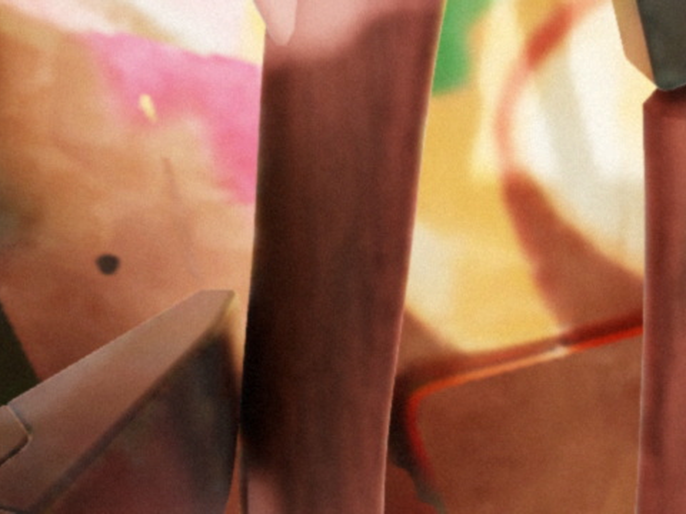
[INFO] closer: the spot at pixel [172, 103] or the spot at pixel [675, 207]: The spot at pixel [675, 207]
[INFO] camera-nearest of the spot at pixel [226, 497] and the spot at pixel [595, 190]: The spot at pixel [226, 497]
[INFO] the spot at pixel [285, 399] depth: 10.2 cm
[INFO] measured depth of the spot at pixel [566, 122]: 19.0 cm
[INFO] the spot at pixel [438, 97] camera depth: 18.9 cm
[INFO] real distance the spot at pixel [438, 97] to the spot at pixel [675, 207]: 9.9 cm
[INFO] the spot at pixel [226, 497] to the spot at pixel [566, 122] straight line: 11.4 cm
